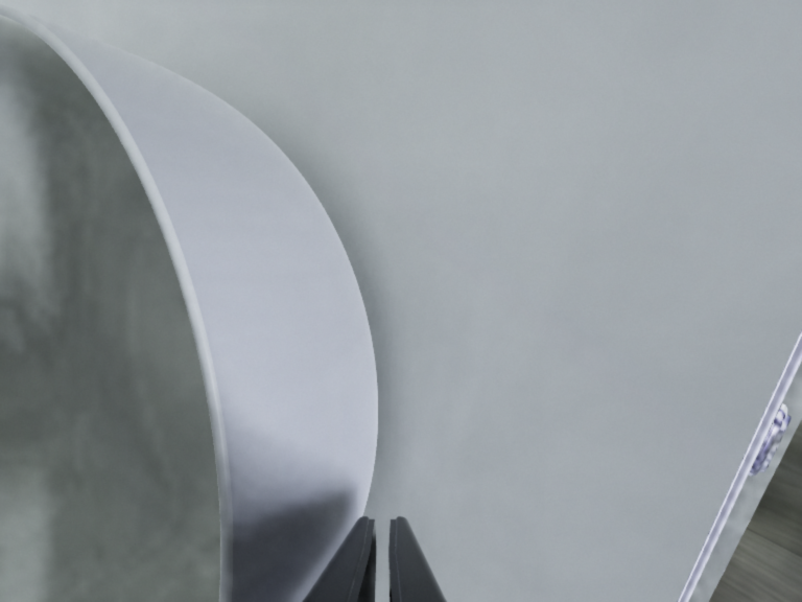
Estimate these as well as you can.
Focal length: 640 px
Could you work out how far sideways the hand must move to line up with the spot at (110, 331)? 0.10 m to the left.
Which side of the fingers is the spot at (237, 336) on, and how far over? 0.02 m to the left.
Should the end effector go left or right so it's aligned with the spot at (56, 113)? Left.
Ignoring left-right and up-down, how far ahead of the fingers along the gripper's pointing direction is the spot at (56, 113)? 0.11 m.
What advance is still needed to bring the fingertips level with the spot at (110, 331)? 0.10 m.
